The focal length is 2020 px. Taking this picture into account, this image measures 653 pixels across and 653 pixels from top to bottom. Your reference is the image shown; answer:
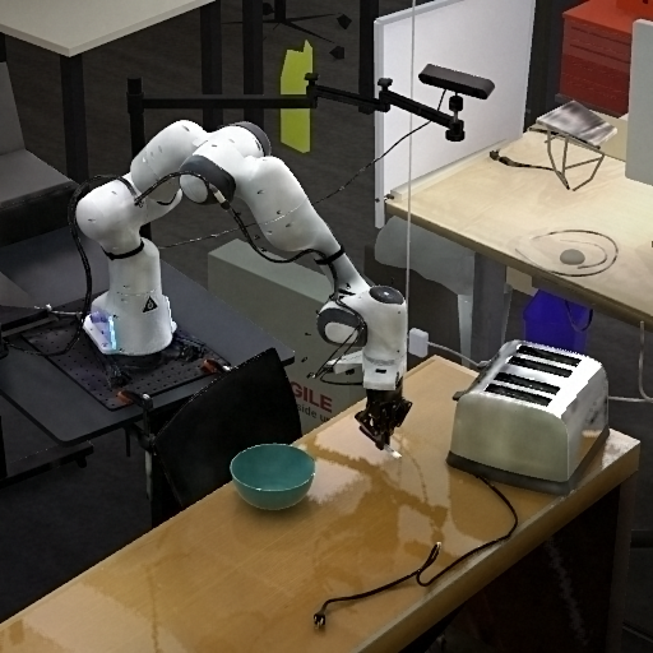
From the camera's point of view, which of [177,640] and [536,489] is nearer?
[177,640]

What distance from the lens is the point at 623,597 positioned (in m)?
4.436

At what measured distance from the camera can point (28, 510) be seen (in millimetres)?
5403

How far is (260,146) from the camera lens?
13.147 ft

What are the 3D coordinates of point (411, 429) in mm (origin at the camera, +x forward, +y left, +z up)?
(4279, -180, -217)

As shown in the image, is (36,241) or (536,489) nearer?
(536,489)

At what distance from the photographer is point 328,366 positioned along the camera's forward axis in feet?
13.412

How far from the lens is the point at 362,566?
12.651 ft

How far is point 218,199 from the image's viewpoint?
389.8cm

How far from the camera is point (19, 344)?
449.5cm

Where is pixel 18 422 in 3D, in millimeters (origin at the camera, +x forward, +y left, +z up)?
(5781, 881, -275)

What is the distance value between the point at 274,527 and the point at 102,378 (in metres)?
0.609

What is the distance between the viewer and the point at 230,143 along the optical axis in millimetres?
3962

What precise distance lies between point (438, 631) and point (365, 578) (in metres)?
0.480

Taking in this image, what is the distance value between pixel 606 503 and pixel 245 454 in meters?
0.793

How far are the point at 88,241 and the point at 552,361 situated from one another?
1316 mm

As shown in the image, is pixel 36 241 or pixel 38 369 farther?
pixel 36 241
